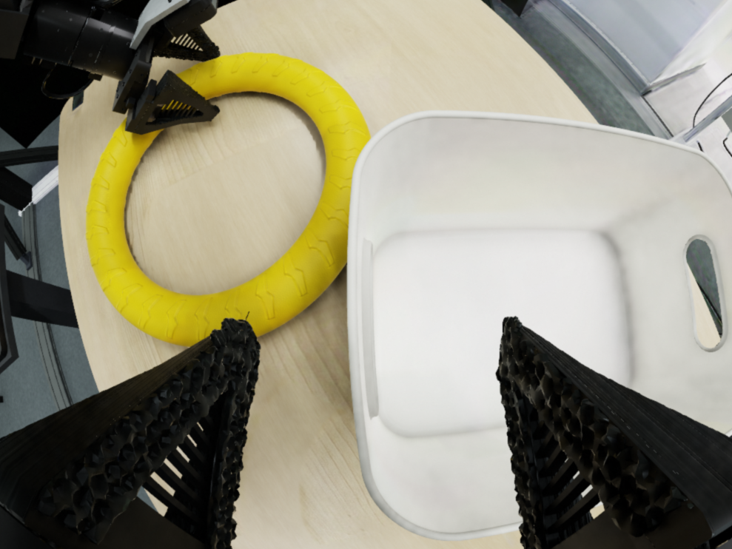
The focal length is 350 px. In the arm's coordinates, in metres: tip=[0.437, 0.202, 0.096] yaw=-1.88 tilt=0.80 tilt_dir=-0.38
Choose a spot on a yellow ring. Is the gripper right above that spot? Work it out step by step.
Yellow ring: pixel (340, 129)
Spot straight below the gripper: (371, 343)
Offset right in the image: about -0.027 m
Offset up in the image: about 0.164 m
Image right, in the arm's axes = (cos(yaw), sin(yaw)) = (cos(-1.88), sin(-1.88)) = (-0.304, -0.953)
Image up, in the arm's axes = (-sin(yaw), cos(yaw)) = (0.953, -0.304)
Move = offset right * image right + offset up * image up = -0.027 * (-0.304, -0.953) + 0.164 * (0.953, -0.304) = (0.164, -0.024) m
New position = tip + move = (0.437, 0.202) + (0.164, -0.024) = (0.601, 0.178) m
Distance to move = sqrt(0.164^2 + (-0.024)^2) = 0.166 m
Lined up (within 0.02 m)? 0.166 >= 0.02, so no
